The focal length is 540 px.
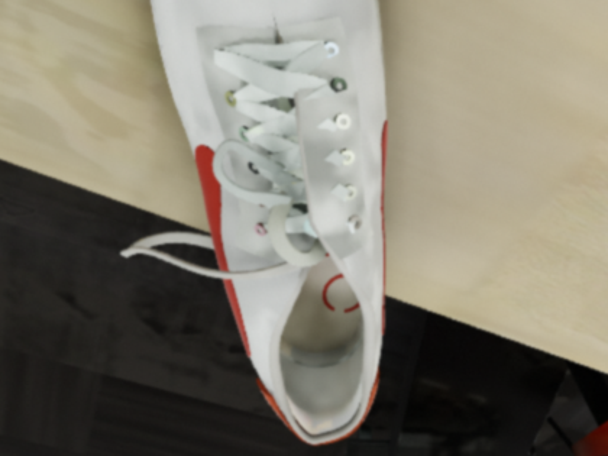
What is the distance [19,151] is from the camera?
0.253 m

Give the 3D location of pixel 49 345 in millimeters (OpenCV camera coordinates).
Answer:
(-691, 325, 1472)

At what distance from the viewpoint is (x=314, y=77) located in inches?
6.98

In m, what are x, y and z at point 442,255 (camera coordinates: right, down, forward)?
(0.071, 0.015, 0.271)

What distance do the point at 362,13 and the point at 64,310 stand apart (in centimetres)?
141.2

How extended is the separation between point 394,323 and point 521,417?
0.393m

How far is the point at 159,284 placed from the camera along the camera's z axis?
135.5 cm

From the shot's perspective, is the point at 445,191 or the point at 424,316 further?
the point at 424,316

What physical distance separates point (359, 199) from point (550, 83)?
108mm

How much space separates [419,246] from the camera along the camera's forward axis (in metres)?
0.269

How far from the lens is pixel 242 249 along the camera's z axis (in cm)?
21.1

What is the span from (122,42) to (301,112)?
0.309 feet

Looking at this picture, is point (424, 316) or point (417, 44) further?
point (424, 316)

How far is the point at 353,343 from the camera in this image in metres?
0.277

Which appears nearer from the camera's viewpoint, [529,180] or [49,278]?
[529,180]

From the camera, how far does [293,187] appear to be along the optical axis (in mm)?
187

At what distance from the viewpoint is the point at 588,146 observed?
0.788 feet

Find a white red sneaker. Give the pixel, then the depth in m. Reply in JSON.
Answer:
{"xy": [277, 158], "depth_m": 0.189}
